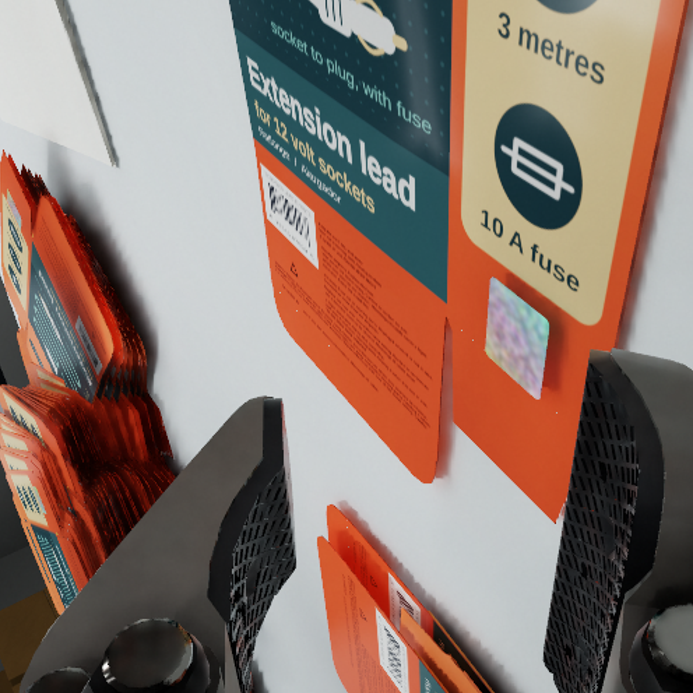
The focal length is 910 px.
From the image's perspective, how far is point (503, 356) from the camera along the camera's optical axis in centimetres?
19.5

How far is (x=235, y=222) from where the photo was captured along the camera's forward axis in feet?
1.092

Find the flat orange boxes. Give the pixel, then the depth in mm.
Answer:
[50, 299], 605 mm

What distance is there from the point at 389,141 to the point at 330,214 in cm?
4.8

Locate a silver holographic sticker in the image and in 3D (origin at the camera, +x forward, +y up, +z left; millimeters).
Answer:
(519,320), at (185, 5, -36)

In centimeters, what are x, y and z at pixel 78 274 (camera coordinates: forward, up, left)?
(52.2, 4.0, 14.9)

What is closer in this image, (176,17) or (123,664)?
(123,664)

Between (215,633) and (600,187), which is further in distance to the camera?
(600,187)

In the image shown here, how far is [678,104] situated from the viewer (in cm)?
13.5

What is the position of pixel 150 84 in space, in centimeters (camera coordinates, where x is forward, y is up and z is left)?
(35.8, 10.1, 7.5)

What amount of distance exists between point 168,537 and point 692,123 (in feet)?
0.314

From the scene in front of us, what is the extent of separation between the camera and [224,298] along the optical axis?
0.380m

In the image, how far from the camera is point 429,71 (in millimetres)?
182

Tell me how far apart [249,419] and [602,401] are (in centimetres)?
4.7

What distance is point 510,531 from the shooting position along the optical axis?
0.235 m

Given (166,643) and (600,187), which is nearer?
(166,643)

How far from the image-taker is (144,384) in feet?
1.932

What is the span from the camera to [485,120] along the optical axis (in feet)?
0.568
